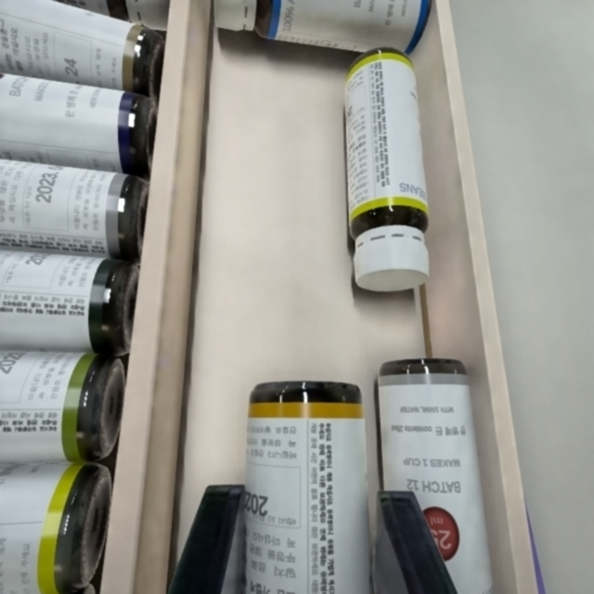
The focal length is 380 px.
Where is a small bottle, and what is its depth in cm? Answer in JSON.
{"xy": [283, 490], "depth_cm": 6.5}
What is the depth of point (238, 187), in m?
0.126
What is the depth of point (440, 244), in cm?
12.1
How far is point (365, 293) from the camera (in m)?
0.125
